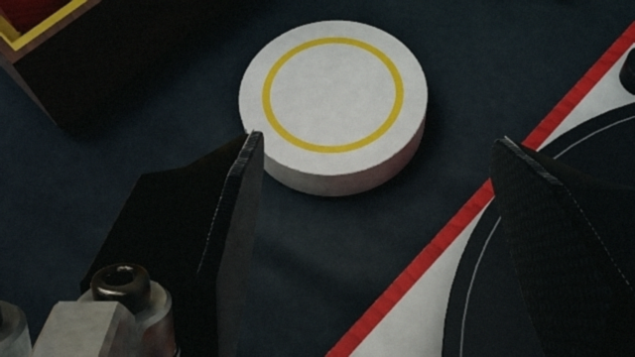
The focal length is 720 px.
**Question:** Along the approach direction, how far must the gripper still advance to reach the white disc near (310,89)?
A: 14 cm B: 5 cm C: 8 cm
**Answer:** A

**Question:** Along the approach direction, how far must the gripper still advance to reach point (546,31)?
A: 18 cm B: 33 cm
**Answer:** A

**Question:** Along the approach direction, how far must the gripper still advance to reach point (421,98)?
A: 7 cm B: 46 cm C: 25 cm D: 14 cm
**Answer:** D

**Question:** Along the approach direction, how far must the gripper still advance to reach point (370,167)?
A: 11 cm B: 17 cm C: 42 cm D: 27 cm
**Answer:** A

**Question:** hand lined up w/ point (421,98) to within 2 cm?
A: No B: Yes
**Answer:** A

**Question:** Gripper frame: point (370,167)'s up/down offset from the tool axis?
A: 6 cm up B: 6 cm down
**Answer:** B

**Question:** Do I correct left or right to get aligned with the white disc near (310,89)?
A: right B: left
**Answer:** B

**Question:** Exercise: find the lateral displacement from the fingertips to point (546,31).
A: 8 cm to the left B: 8 cm to the right
**Answer:** B

